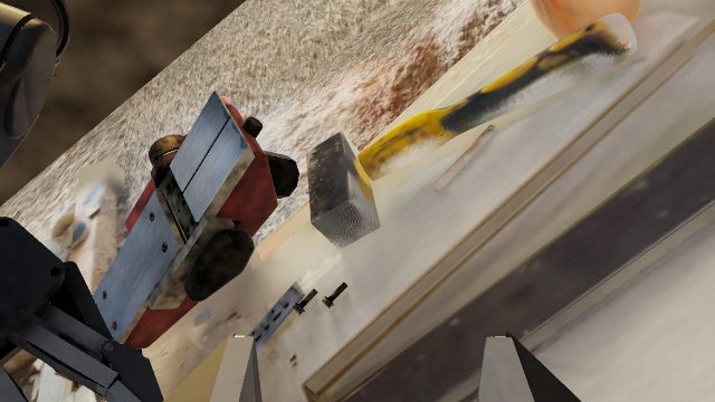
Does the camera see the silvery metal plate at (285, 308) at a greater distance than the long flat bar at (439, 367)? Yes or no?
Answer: Yes.
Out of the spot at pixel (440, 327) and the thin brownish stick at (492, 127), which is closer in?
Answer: The spot at pixel (440, 327).
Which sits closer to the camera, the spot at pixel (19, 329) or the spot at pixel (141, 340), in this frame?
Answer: The spot at pixel (19, 329).
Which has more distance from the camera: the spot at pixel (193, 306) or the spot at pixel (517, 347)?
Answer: The spot at pixel (193, 306).
